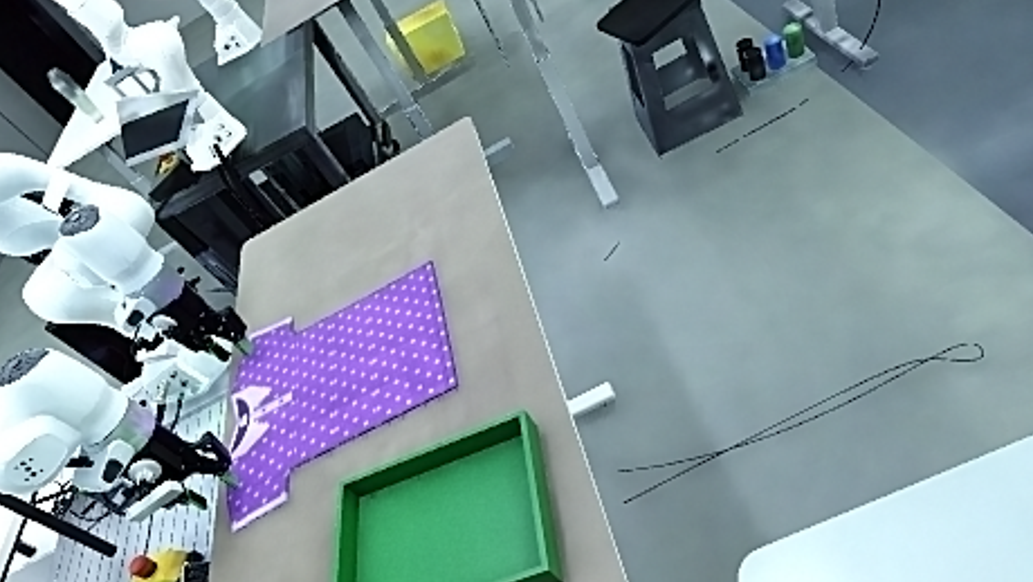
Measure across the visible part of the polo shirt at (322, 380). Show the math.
True size ~ 43.6 cm
Edges: (231, 443), (442, 300)
Size in the image = sqrt((442 - 231)**2 + (443 - 300)**2) = 255 px
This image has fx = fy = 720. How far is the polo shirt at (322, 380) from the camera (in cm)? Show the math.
Distance from the camera = focal length * true size / size in the image = 720 * 43.6 / 255 = 123.1 cm
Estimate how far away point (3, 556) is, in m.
1.394
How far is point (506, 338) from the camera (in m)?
1.106
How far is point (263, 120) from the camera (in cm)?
246.1
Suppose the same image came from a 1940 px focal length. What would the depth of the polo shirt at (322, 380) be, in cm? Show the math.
Distance from the camera = focal length * true size / size in the image = 1940 * 43.6 / 255 = 331.7 cm
